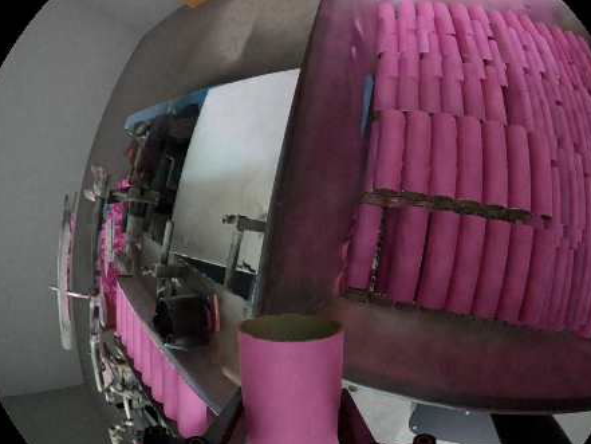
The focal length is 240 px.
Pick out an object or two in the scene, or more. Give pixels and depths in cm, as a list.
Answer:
- black hollow cylinder (193, 318): 29.0 cm
- pink roll (291, 421): 7.9 cm

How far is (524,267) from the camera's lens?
27.0 centimetres

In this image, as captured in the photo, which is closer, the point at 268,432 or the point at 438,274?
the point at 268,432

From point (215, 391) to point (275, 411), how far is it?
23.9cm

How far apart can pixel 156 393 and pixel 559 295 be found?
2.724 feet

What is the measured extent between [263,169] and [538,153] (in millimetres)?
559

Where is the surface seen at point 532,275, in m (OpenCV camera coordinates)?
(0.413, 0.087, 0.263)

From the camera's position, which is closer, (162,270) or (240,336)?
(240,336)

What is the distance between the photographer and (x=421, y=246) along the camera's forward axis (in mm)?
380

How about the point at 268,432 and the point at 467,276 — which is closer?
the point at 268,432

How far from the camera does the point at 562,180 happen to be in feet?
0.87

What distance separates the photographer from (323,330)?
0.13 meters

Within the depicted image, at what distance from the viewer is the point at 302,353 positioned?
0.09m

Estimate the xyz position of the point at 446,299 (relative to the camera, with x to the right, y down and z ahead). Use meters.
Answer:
(0.264, 0.133, 0.344)

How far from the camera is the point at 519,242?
0.28 meters

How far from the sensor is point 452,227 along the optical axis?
0.35 meters

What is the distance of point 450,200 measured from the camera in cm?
38.3

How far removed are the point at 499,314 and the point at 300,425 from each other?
0.41m
